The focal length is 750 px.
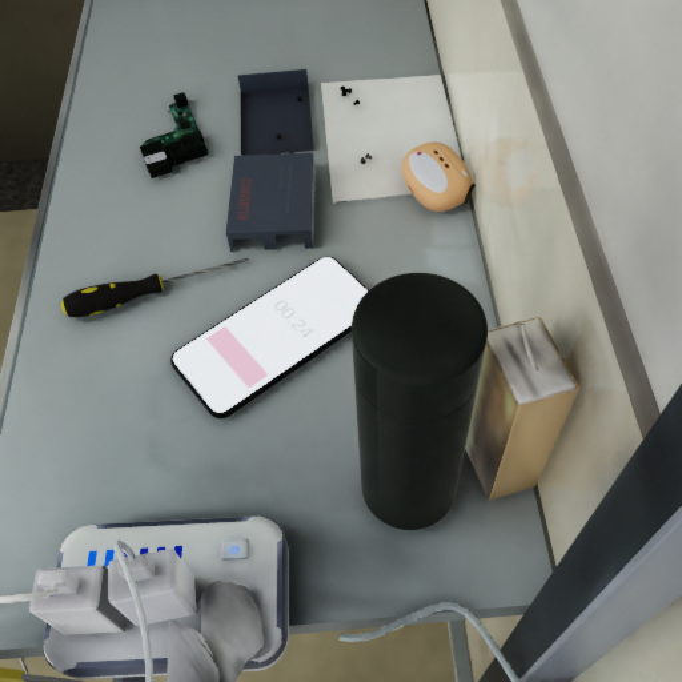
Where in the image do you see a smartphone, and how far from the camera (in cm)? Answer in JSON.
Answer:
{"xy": [295, 325], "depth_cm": 60.0}

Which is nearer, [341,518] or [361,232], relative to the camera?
[341,518]

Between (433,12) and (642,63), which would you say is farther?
(433,12)

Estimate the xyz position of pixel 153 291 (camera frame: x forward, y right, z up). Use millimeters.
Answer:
(626, -156, 42)

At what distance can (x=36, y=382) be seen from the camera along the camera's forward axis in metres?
0.592

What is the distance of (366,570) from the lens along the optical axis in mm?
497

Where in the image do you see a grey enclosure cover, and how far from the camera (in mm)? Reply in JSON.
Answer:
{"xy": [281, 193], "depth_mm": 660}

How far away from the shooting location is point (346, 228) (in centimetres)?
66.8

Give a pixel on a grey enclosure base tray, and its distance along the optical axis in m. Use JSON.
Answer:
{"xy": [264, 104], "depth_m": 0.766}

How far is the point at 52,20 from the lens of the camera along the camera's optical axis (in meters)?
1.515

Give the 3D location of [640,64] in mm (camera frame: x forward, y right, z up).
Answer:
(336, 134, 124)

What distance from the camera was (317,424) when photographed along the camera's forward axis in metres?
0.560

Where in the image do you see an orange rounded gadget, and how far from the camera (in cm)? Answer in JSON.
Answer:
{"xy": [444, 187], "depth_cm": 65.3}

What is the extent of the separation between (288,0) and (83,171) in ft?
1.086

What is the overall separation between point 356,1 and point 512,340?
0.585 m

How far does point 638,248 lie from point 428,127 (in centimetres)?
42.2

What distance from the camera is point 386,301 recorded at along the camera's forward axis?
1.223 feet

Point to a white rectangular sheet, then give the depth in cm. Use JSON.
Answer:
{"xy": [396, 104], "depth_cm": 75.5}

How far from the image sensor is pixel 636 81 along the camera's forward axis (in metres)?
0.341

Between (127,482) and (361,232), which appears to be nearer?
(127,482)

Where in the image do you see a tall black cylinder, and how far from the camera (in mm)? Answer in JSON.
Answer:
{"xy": [424, 344], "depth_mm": 358}

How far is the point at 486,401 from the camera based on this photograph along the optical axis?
1.520ft

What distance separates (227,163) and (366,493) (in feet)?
1.229
